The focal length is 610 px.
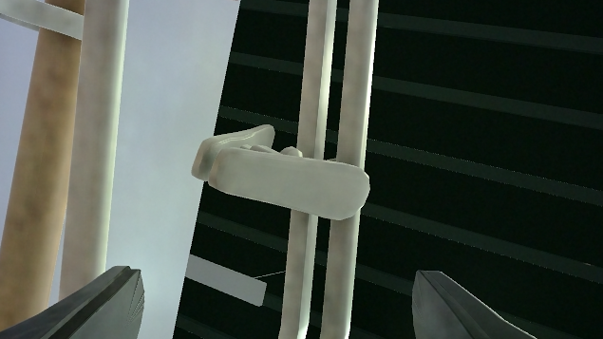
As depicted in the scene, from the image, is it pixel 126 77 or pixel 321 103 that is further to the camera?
pixel 126 77

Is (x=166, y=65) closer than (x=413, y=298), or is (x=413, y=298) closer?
(x=413, y=298)

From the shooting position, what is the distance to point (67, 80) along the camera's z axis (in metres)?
0.323

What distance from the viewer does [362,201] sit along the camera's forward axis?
0.175 meters

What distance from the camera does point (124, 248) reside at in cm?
69.6

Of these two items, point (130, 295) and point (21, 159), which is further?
point (21, 159)

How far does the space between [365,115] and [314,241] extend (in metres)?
0.044

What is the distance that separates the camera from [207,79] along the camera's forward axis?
75.9 centimetres

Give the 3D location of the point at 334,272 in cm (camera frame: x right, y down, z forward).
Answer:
(1.0, 3.2, 18.7)

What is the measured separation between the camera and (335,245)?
18.7 centimetres

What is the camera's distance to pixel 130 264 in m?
0.710

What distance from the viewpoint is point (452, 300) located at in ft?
0.386

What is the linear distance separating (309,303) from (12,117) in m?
0.436

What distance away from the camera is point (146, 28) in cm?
65.3

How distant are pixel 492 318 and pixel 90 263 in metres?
0.150

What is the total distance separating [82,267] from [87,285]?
0.094 metres

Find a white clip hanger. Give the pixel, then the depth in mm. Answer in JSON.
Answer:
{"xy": [285, 174], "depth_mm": 150}

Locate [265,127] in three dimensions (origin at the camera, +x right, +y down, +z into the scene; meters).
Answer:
(-0.010, -0.012, 0.176)
